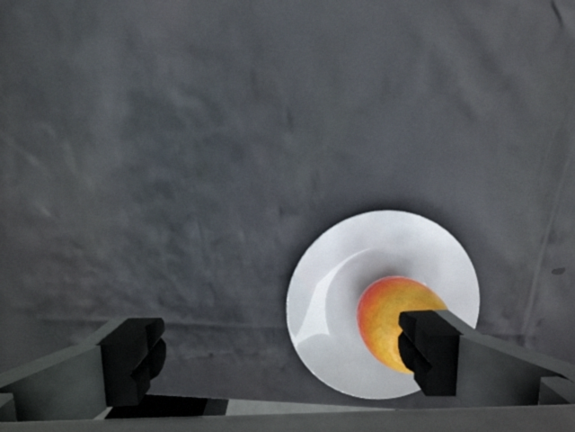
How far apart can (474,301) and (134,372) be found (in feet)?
0.88

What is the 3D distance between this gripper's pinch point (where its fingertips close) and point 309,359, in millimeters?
172

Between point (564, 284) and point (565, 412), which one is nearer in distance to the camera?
point (565, 412)

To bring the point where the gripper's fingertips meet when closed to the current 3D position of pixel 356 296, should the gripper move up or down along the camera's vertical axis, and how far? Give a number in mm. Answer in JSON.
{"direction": "down", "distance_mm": 36}

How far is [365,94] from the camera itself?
0.742 feet

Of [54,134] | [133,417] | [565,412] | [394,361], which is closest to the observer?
[565,412]

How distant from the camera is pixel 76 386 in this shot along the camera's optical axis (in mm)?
62

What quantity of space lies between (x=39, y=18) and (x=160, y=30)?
0.10m

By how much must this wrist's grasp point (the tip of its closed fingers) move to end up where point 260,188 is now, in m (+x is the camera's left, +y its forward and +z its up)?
(0.023, 0.143, 0.064)

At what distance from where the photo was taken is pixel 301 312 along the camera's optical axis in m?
0.23

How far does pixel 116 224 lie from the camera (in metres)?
0.23

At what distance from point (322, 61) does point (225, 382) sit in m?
0.31

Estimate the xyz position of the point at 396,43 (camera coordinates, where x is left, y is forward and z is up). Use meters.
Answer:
(-0.095, 0.223, 0.149)

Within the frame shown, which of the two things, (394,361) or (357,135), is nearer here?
(394,361)

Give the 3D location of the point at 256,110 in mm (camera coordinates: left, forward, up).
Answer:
(27, 224, 92)

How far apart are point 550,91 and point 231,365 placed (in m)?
0.39

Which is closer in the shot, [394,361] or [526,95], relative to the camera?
[394,361]

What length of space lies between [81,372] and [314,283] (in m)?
0.19

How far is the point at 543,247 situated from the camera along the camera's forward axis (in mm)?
246

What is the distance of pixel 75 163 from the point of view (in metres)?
0.22

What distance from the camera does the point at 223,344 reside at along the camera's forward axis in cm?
24.4

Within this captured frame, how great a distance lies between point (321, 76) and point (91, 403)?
0.24 metres

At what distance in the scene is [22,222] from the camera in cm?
22.6

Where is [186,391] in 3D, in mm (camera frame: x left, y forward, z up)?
(97, 247, -169)

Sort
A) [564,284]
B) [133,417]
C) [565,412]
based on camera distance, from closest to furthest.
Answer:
[565,412] < [564,284] < [133,417]

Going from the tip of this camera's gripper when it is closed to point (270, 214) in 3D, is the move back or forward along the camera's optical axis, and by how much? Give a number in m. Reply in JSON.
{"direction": "forward", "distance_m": 0.146}

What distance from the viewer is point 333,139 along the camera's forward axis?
229mm
